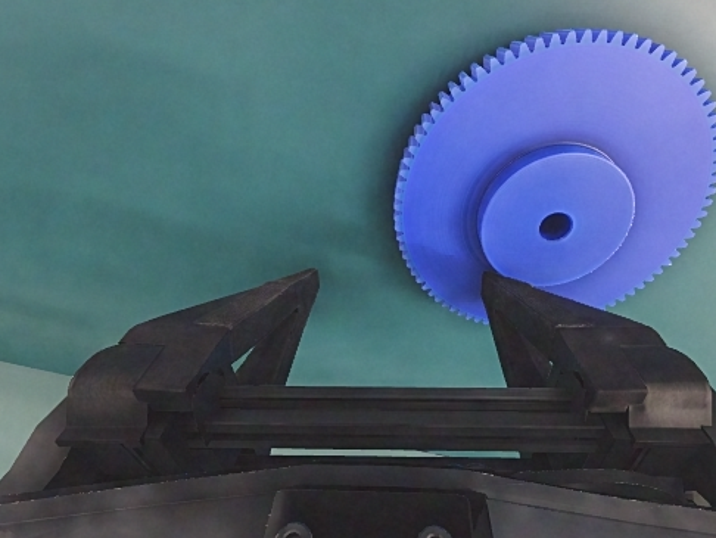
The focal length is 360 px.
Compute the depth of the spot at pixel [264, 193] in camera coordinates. Approximately 164mm.
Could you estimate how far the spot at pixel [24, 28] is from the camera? Approximately 143mm.
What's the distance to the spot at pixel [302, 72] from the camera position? Approximately 134mm.
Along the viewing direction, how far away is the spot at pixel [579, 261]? Approximately 131mm.
